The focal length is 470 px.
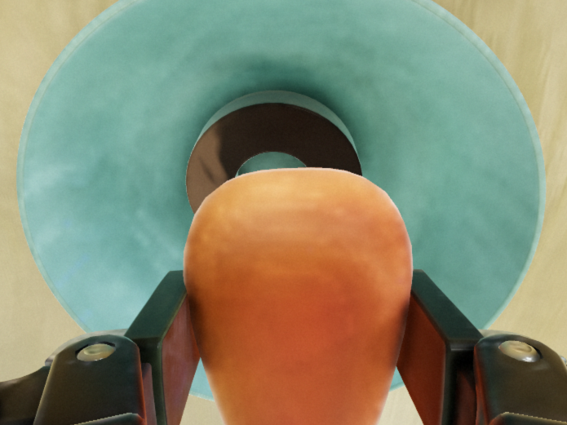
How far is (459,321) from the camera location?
82 mm

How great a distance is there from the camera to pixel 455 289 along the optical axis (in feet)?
0.62

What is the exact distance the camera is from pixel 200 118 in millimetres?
202

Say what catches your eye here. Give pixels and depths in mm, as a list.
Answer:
- orange-red rounded block [317,353]: 96 mm

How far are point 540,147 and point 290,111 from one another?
0.09 meters

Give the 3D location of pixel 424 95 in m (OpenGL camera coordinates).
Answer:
(0.054, 0.045, -0.180)

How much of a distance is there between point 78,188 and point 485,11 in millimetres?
172

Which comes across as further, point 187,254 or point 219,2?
point 219,2

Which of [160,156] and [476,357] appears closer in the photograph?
[476,357]

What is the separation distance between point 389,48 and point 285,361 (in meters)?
0.12

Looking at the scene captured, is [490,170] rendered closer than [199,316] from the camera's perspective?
No

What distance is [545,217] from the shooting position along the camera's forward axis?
8.96 inches

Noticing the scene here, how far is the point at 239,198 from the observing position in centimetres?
8.8

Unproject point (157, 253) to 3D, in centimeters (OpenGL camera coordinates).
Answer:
(-5.9, -1.9, -21.7)

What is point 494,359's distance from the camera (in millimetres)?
64

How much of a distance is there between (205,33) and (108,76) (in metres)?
0.04

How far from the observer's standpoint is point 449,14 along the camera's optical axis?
11.8 cm

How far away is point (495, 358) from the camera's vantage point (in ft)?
0.21
